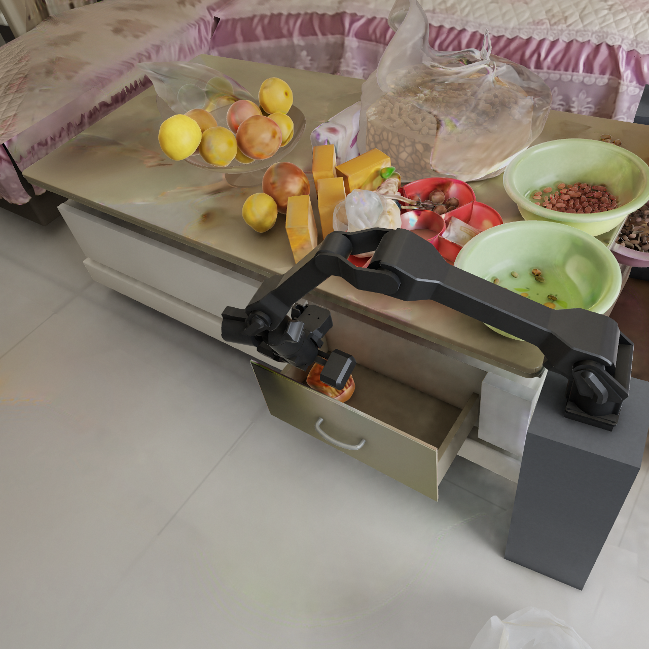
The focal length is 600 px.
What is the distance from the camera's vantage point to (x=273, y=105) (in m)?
1.256

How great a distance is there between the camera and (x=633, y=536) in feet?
3.684

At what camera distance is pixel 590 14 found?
161.4cm

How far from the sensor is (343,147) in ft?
4.100

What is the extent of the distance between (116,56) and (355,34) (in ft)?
2.765

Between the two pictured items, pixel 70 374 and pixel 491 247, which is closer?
pixel 491 247

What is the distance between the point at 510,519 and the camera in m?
1.180

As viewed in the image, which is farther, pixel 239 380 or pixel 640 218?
pixel 239 380

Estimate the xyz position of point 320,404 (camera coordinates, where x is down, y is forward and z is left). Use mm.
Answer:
(144, 1065, 8)

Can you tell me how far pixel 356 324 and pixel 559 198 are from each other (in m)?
0.445

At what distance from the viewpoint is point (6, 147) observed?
70.79 inches

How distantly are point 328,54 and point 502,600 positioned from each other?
5.669 ft

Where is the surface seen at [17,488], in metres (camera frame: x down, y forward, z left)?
(0.386, 1.407, 0.726)

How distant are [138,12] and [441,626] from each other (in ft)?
7.675

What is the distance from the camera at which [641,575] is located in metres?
1.076

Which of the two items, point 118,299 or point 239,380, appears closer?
point 239,380

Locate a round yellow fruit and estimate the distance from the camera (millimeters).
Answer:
[219, 141], 1142 millimeters

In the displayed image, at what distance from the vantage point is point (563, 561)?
3.358 ft
